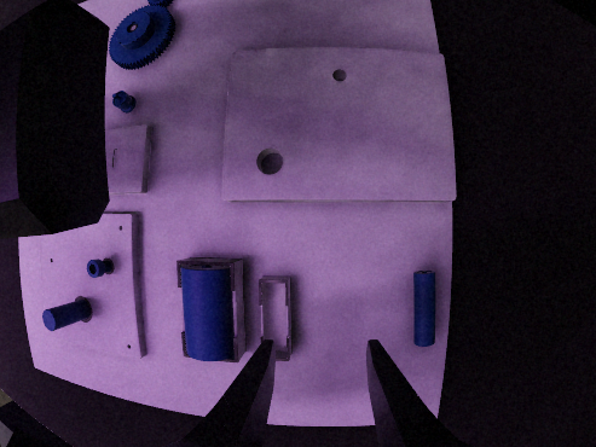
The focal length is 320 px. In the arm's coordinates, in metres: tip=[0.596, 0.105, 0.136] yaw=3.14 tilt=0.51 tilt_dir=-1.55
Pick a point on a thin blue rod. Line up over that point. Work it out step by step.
Thin blue rod: at (427, 335)
Spot straight below the gripper: (323, 303)
Offset right in the picture ≈ 0.067 m
Offset up in the picture ≈ -0.020 m
Picture right, in the arm's axes = (cos(yaw), sin(yaw)) = (cos(3.14), sin(3.14)) = (-1.000, 0.002)
Picture up, in the arm's axes = (-sin(yaw), cos(yaw)) = (-0.002, -1.000)
Move = offset right × picture right + offset up × picture up = 0.067 × (-1.000, 0.002) + (-0.020) × (-0.002, -1.000) = (-0.067, 0.020) m
Target = tip + move = (0.596, 0.105) + (-0.067, 0.020) = (0.529, 0.125) m
Distance to move = √((-0.067)² + 0.020²) = 0.070 m
Lined up before the move (within 0.02 m)? 0.070 ≥ 0.02, so no
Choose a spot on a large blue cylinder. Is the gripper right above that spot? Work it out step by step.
Large blue cylinder: at (196, 285)
Spot straight below the gripper: (323, 303)
Offset right in the picture ≈ -0.073 m
Offset up in the picture ≈ 0.016 m
Picture right, in the arm's axes = (cos(yaw), sin(yaw)) = (cos(3.14), sin(3.14)) = (-1.000, 0.002)
Picture up, in the arm's axes = (-sin(yaw), cos(yaw)) = (-0.002, -1.000)
Move = offset right × picture right + offset up × picture up = -0.073 × (-1.000, 0.002) + 0.016 × (-0.002, -1.000) = (0.073, -0.016) m
Target = tip + move = (0.596, 0.105) + (0.073, -0.016) = (0.669, 0.089) m
Distance to move = √(0.073² + (-0.016)²) = 0.075 m
Lined up (within 0.02 m)? 0.075 ≥ 0.02, so no
